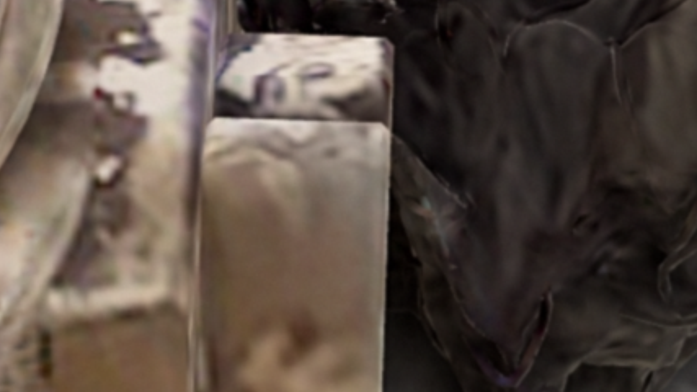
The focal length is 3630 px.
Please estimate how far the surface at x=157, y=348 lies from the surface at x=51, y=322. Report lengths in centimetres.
0.9 cm
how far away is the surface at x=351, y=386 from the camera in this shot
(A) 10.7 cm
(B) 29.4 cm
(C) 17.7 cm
(B)
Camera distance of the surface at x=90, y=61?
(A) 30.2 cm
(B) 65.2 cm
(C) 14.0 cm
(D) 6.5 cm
(A)
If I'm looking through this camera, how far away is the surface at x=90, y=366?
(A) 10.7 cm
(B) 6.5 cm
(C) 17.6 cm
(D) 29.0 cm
(D)
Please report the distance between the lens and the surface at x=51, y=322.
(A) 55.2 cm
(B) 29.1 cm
(B)
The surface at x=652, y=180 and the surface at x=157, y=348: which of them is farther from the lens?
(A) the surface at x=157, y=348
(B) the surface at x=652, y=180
(B)
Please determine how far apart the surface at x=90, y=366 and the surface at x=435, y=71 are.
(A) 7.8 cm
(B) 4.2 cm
(A)
